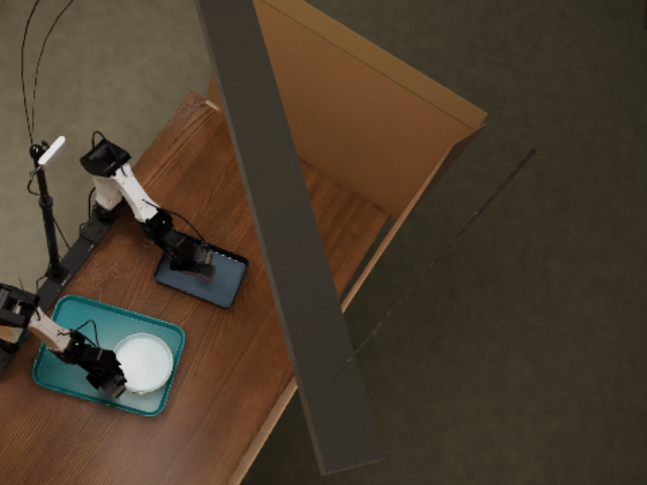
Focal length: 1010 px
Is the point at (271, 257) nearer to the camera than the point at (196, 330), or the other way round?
Looks like the point at (271, 257).
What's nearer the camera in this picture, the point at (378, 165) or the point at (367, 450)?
The point at (367, 450), by the look of it.
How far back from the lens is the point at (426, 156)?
Around 3.06m.
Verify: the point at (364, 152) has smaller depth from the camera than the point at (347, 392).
nope
